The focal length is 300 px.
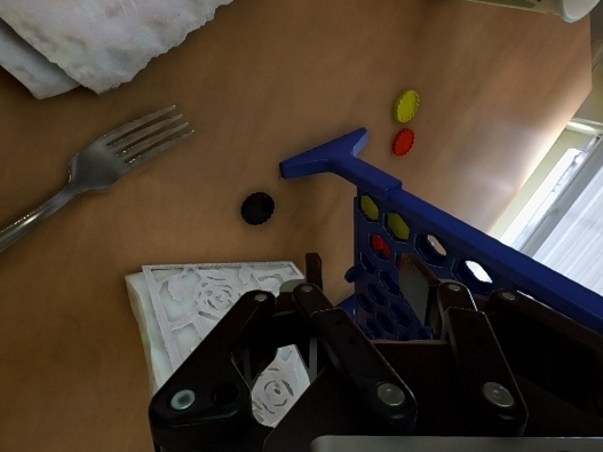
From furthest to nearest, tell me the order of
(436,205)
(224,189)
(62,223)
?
(436,205) → (224,189) → (62,223)

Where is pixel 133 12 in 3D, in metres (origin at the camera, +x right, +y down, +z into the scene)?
(-0.080, -0.102, 0.142)

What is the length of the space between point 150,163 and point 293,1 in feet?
0.483

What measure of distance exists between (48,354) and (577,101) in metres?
0.894

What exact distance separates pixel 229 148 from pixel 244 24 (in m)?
0.082

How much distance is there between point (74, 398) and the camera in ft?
0.885

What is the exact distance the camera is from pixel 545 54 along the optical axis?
1.393ft

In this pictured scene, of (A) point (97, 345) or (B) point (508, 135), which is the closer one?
(A) point (97, 345)

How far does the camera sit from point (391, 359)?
0.288 ft

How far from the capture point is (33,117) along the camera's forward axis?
16.0cm

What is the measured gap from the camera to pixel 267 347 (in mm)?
116

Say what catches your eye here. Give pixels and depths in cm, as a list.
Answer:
- white rectangular block (177, 284): 23.7 cm
- silver fork (86, 174): 18.2 cm
- black token (259, 201): 26.6 cm

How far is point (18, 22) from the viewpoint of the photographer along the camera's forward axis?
123 millimetres

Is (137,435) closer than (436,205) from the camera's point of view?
Yes

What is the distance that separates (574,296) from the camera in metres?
0.146

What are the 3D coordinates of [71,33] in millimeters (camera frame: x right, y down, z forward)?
(-103, -86, 133)

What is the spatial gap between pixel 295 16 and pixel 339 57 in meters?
0.051

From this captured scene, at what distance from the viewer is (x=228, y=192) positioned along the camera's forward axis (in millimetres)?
249
